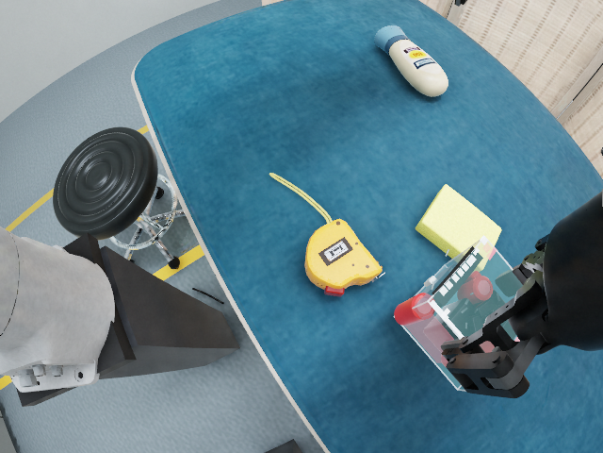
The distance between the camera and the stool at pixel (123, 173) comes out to 71 cm.
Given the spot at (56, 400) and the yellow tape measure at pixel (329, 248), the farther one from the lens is the spot at (56, 400).
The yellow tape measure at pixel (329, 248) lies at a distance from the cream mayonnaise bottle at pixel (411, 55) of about 36 cm.
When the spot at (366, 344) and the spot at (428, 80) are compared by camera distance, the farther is the spot at (428, 80).
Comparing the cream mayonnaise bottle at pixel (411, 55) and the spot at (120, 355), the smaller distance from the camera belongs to the spot at (120, 355).
